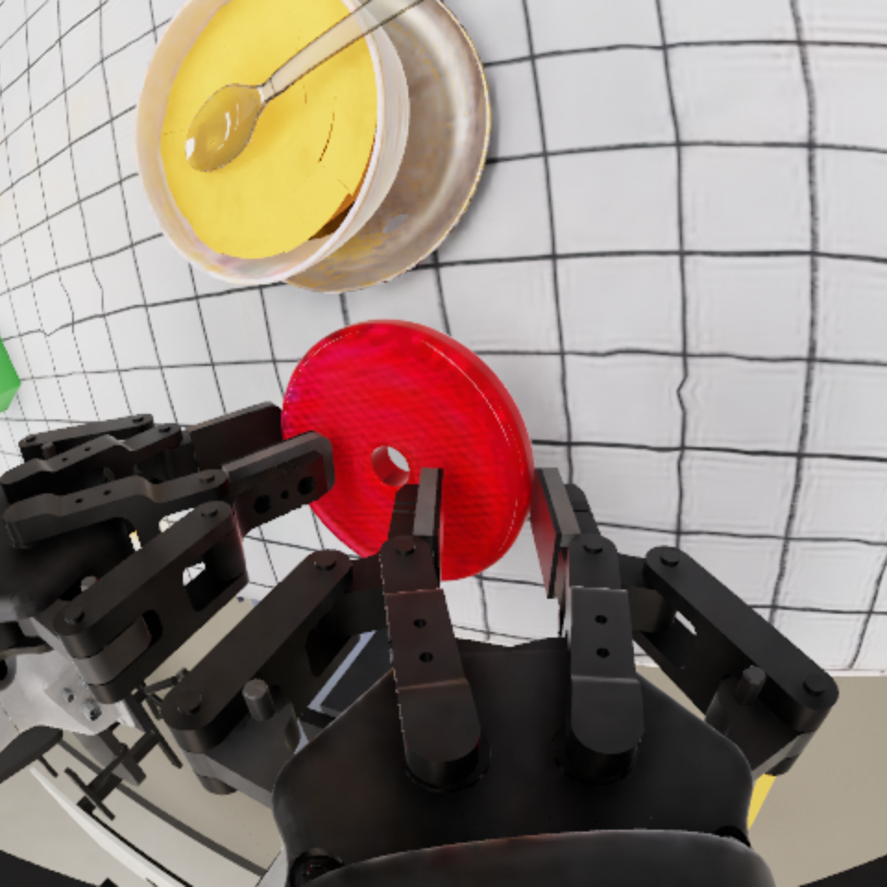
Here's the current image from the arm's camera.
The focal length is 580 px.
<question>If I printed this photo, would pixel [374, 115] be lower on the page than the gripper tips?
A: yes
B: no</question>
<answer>B</answer>
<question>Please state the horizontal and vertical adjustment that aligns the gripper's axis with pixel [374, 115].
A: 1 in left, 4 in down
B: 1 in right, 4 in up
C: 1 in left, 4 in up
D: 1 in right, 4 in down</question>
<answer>C</answer>
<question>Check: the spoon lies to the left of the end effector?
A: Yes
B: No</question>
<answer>A</answer>
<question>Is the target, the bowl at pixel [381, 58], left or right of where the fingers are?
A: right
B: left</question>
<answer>B</answer>
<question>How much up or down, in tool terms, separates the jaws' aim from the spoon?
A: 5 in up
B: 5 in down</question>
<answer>A</answer>
